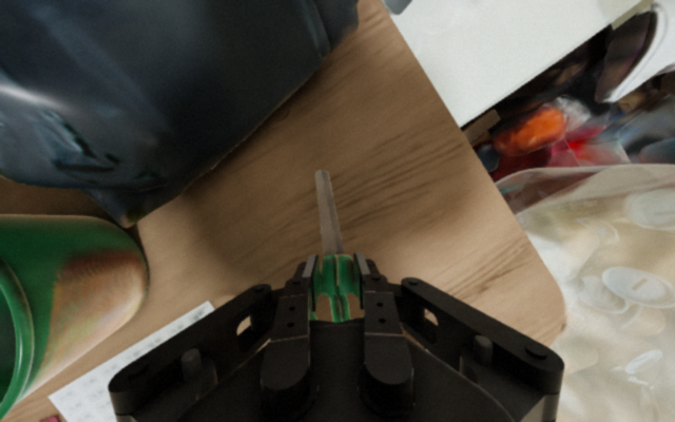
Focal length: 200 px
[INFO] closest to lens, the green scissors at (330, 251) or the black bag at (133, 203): green scissors
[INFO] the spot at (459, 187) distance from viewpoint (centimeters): 24
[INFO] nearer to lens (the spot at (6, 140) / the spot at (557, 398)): spot at (557, 398)
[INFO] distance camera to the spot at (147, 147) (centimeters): 17
